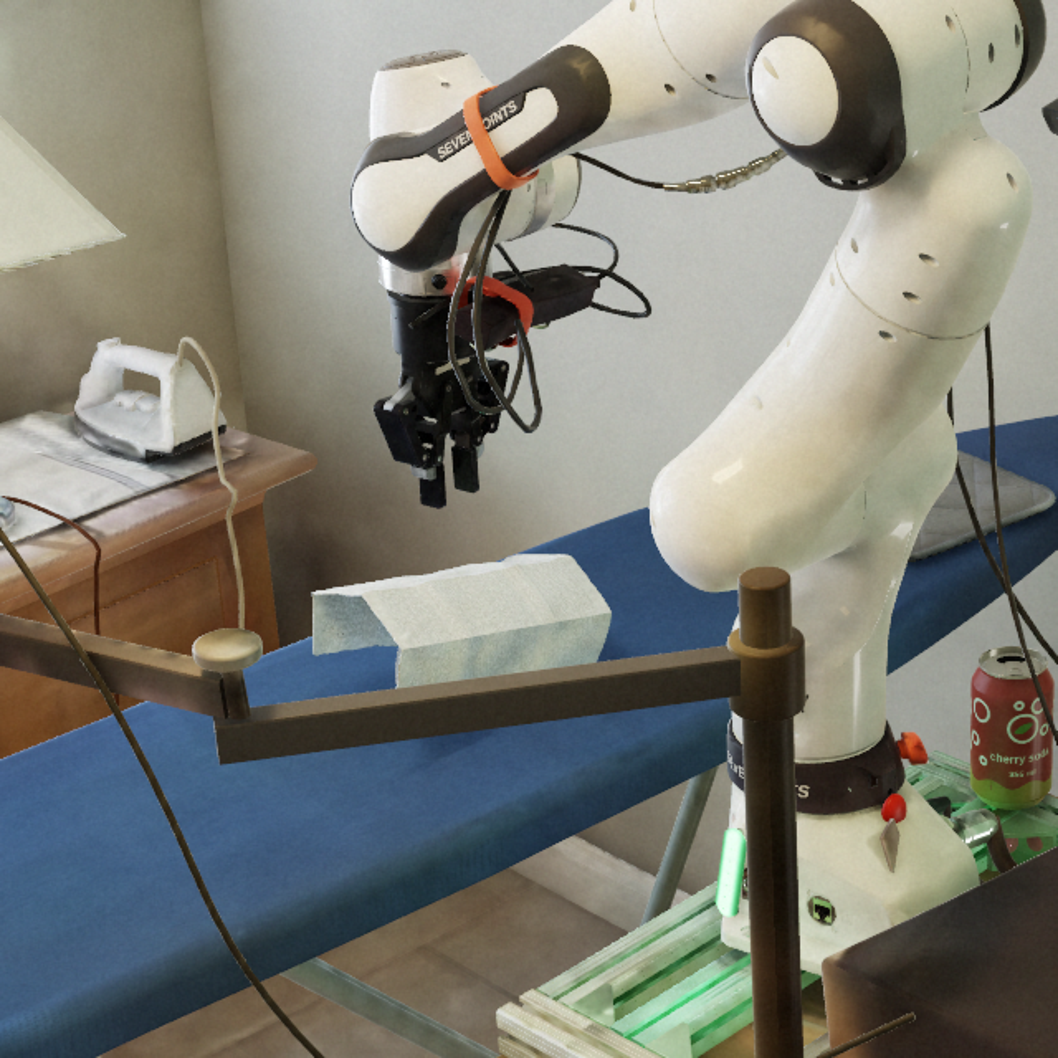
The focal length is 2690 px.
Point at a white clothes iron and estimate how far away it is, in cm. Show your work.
Position in the image: (124, 415)
Endpoints: (132, 461), (162, 352)
Apparent size = sqrt((162 - 132)**2 + (461 - 352)**2) = 113 px
Physical size ~ 14.3 cm
Distance = focal length * physical size / apparent size = 2690 * 14.3 / 113 = 340.4 cm
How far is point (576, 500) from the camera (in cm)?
336.5
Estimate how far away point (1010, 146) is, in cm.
266.0
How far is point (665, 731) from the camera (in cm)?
218.1
